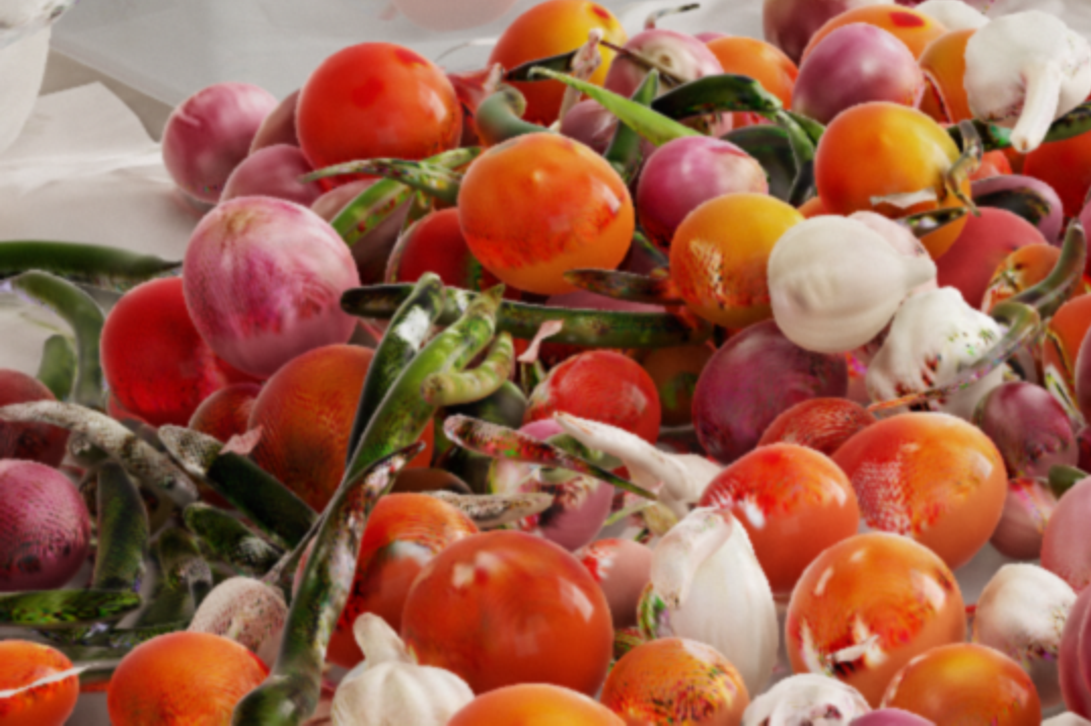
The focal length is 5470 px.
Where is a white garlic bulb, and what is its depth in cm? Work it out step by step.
Location: (1027, 55)
Edge pixels: (985, 123), (1064, 22)
Size in pixels = √((1064 − 985)² + (123 − 22)²) = 128 px
Actual size ≈ 3.7 cm
Depth = focal length × actual size / size in pixels = 5470 × 3.7 / 128 = 158.1 cm
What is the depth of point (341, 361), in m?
1.502
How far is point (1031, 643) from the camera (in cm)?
134.4
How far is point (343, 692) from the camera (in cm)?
134.4
